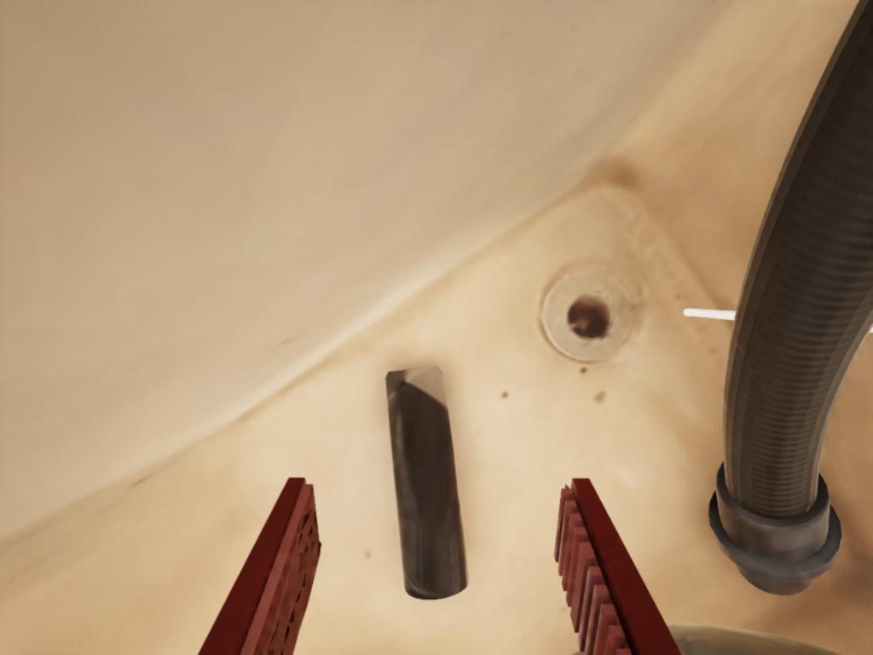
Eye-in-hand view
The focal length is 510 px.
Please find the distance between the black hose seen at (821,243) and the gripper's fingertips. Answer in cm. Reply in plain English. Distance from the claw tips to the black hose seen at (821,243) is estimated at 11.4 cm.
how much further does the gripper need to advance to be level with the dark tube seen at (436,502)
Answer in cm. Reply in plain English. The remaining forward travel before the fingers are even with the dark tube seen at (436,502) is 10.9 cm.
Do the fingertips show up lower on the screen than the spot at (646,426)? Yes.
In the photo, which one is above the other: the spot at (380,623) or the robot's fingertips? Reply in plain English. In the photo, the robot's fingertips are above the spot at (380,623).
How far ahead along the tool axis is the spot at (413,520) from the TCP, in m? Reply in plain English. To be level with the spot at (413,520), the gripper must still advance 0.106 m.
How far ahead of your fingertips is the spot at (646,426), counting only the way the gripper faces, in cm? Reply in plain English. The gripper's remaining advance to be level with the spot at (646,426) is 15.6 cm.
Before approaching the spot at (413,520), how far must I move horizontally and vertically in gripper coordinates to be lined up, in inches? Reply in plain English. Aligning the claw with the spot at (413,520) in the tool frame takes 0.5 in to the left and 3.8 in down.
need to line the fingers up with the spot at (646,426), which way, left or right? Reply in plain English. Measured against the claw, the spot at (646,426) lies right.
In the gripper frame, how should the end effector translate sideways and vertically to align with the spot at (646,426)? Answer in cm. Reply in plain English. To center the spot at (646,426) on the tool axis, the gripper moves 12.0 cm to the right and 7.4 cm down.
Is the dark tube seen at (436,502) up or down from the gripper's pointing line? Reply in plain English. In the gripper's frame, the vertical direction toward the dark tube seen at (436,502) is down.
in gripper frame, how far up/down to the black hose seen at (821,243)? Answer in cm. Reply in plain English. The gripper's vertical error to the black hose seen at (821,243), expressed in its own frame, is 5.9 cm up.
